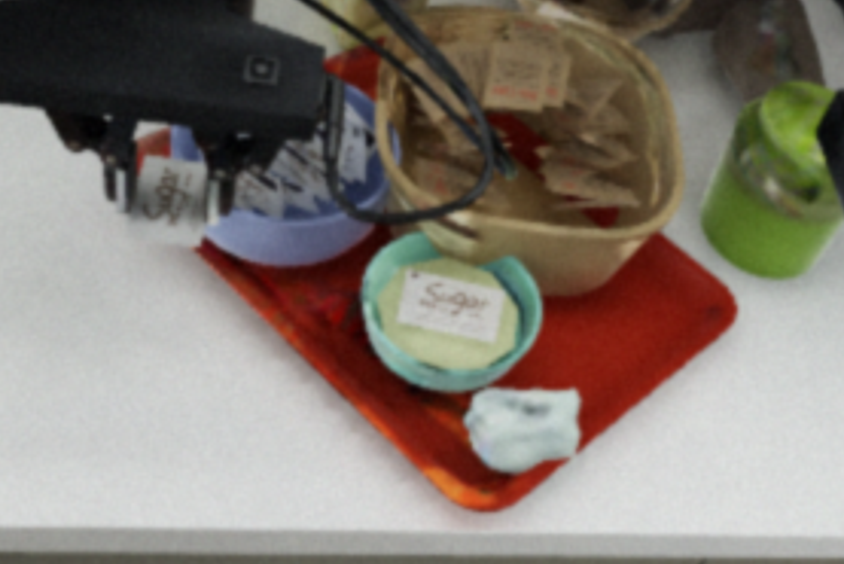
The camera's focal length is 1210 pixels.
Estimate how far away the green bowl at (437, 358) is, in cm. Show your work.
Real size ≈ 10.6 cm
Opposite edges: (363, 294), (532, 339)
Size in pixels = sqrt((532 - 363)^2 + (339 - 294)^2) = 175 px
Distance from the camera = focal length * real size / size in pixels = 1210 * 10.6 / 175 = 73.3 cm
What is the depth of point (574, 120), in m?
0.846
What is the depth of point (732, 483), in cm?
75.7
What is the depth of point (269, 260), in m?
0.744
